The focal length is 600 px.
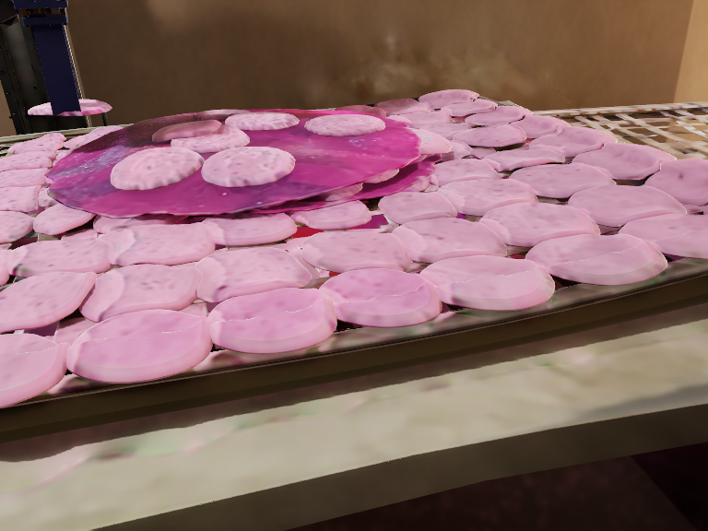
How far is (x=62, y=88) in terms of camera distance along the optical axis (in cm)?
59.7

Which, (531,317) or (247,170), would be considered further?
(247,170)

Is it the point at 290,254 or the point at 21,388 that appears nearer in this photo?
the point at 21,388

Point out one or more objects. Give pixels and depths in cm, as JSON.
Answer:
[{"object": "pink disc", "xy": [89, 109], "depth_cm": 62.2}]

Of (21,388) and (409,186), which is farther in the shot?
(409,186)

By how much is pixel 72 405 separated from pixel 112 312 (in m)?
0.068

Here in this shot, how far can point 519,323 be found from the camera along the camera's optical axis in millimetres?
347

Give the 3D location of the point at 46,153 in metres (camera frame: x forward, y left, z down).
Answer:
(0.672, 0.347, -0.126)

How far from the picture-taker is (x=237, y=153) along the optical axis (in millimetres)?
530

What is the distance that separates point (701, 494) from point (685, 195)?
23.6 cm

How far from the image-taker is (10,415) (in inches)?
11.43

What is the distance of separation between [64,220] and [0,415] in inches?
8.84

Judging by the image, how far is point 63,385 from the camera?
0.290 metres

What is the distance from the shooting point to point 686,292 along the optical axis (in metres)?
0.375

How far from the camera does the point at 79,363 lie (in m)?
0.297

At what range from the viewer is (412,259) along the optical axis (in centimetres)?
41.2

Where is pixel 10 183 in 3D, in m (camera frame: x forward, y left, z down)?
(0.577, 0.333, -0.079)

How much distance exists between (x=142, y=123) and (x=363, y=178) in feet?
1.150
